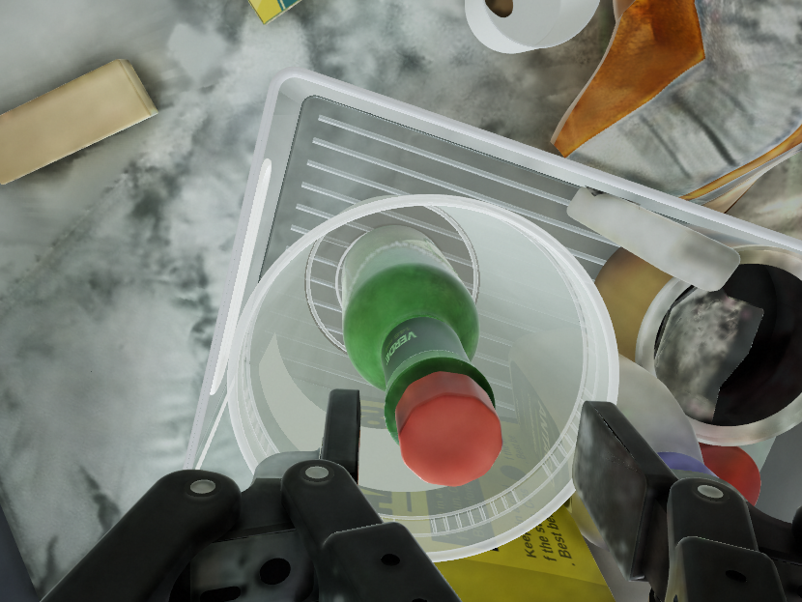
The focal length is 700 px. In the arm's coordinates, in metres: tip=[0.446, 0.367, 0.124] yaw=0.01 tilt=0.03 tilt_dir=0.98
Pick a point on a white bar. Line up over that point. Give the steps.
White bar: at (632, 220)
Where the gripper would land: (404, 271)
Gap right in the picture ≈ 0.080 m
Gap up in the picture ≈ 0.036 m
Picture right, in the arm's axes = (cos(yaw), sin(yaw)) = (cos(0.01), sin(0.01)) = (1.000, 0.010)
Picture up, in the arm's axes = (-sin(yaw), cos(yaw)) = (-0.010, 1.000)
Move = gap right × picture right + gap up × picture up = 0.080 × (1.000, 0.010) + 0.036 × (-0.010, 1.000) = (0.080, 0.037) m
Goal = tip + move = (0.446, 0.367) + (0.080, 0.037) = (0.526, 0.404) m
Length of the move = √(0.080² + 0.037²) = 0.088 m
Lined up before the move (within 0.02 m)? 0.088 ≥ 0.02, so no
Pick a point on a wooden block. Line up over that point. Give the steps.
Wooden block: at (110, 91)
Where the gripper would land: (404, 271)
Gap right in the picture ≈ -0.132 m
Gap up in the picture ≈ 0.074 m
Picture right, in the arm's axes = (cos(yaw), sin(yaw)) = (cos(0.01), sin(0.01)) = (1.000, 0.010)
Picture up, in the arm's axes = (-sin(yaw), cos(yaw)) = (-0.010, 1.000)
Move = gap right × picture right + gap up × picture up = -0.132 × (1.000, 0.010) + 0.074 × (-0.010, 1.000) = (-0.133, 0.073) m
Goal = tip + move = (0.446, 0.367) + (-0.133, 0.073) = (0.313, 0.440) m
Length of the move = √((-0.133)² + 0.073²) = 0.152 m
Lined up before the move (within 0.02 m)? 0.152 ≥ 0.02, so no
